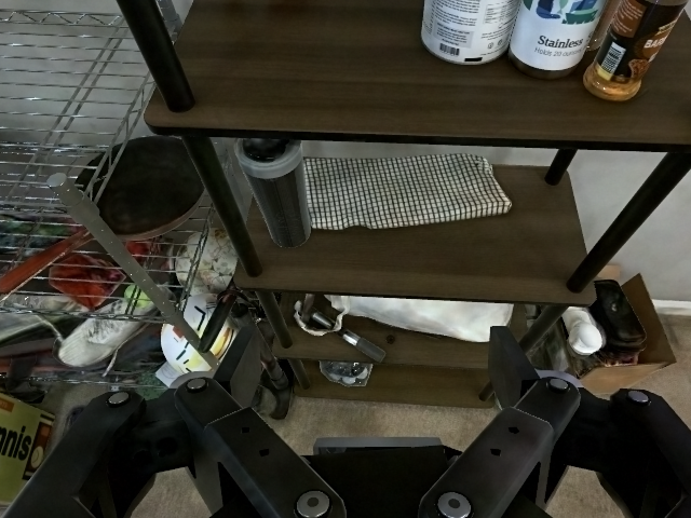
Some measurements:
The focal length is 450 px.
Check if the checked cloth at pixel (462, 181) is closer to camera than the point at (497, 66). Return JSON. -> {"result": false}
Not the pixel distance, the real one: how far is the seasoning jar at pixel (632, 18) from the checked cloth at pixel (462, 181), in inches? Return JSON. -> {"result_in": 17.9}
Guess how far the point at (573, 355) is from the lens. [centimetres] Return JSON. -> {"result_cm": 122.1}
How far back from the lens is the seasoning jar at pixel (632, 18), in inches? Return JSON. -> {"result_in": 15.2}
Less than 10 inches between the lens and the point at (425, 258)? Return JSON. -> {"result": false}
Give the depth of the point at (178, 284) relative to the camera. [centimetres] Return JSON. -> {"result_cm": 132.5}
